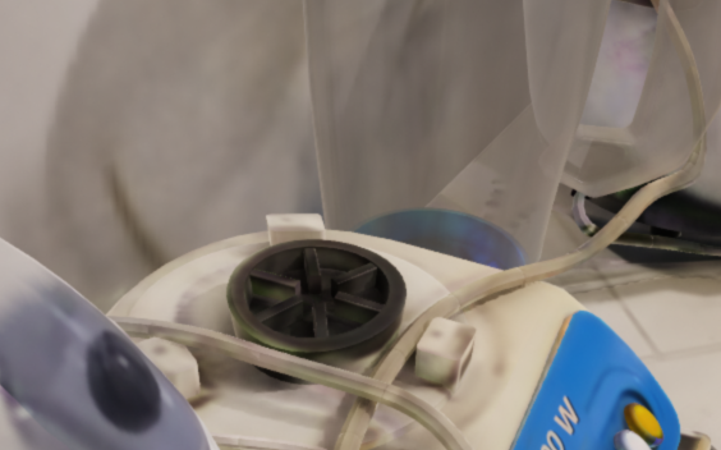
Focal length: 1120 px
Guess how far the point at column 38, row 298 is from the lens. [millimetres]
212 millimeters.
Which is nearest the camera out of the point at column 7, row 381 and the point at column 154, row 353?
The point at column 7, row 381.
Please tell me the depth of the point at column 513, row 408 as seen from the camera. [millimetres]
328 millimeters.
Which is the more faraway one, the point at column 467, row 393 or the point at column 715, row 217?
The point at column 715, row 217.
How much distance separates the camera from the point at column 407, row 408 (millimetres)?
303 millimeters.
